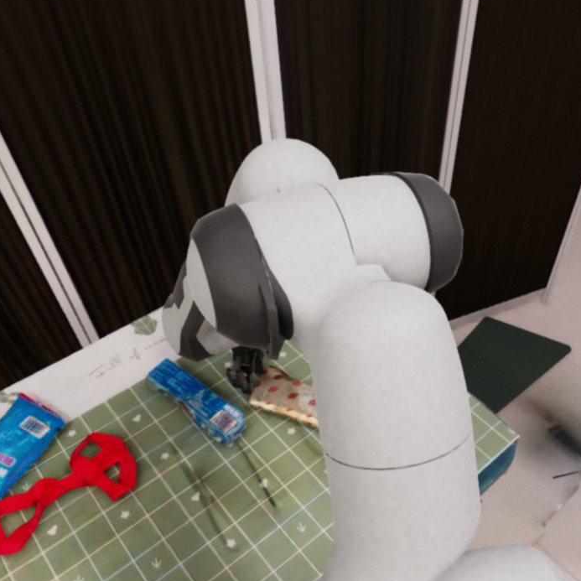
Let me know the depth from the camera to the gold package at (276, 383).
It's roughly 1062 mm from the lens.
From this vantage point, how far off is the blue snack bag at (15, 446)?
971 mm from the camera.
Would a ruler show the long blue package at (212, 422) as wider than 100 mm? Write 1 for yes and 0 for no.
0
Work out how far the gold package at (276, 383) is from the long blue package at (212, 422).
Best guess: 136 mm.
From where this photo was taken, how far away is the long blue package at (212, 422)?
The camera is 993 mm from the long blue package at (212, 422).
